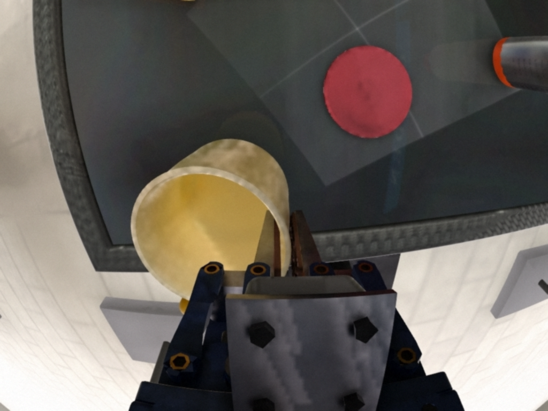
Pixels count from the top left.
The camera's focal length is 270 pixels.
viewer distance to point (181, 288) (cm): 16.2
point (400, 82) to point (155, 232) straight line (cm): 24.3
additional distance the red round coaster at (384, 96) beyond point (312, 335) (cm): 18.6
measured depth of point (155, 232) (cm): 16.4
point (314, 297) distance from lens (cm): 3.9
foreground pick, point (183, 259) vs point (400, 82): point (183, 259)
